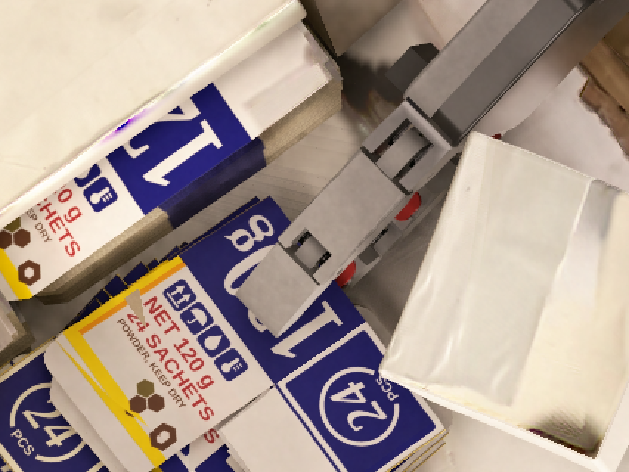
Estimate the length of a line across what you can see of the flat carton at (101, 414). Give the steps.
True size ≈ 8.9 cm
Endpoints: (44, 362), (159, 466)
Size in the image = √((159 - 44)² + (466 - 362)²) = 155 px
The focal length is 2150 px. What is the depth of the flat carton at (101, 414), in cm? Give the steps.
Depth = focal length · true size / size in the image = 2150 · 8.9 / 155 = 123.5 cm
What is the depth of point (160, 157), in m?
1.193
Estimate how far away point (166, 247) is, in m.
1.336
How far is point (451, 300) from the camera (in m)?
1.042
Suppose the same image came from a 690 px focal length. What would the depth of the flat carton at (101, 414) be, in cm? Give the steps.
Depth = focal length · true size / size in the image = 690 · 8.9 / 155 = 39.6 cm
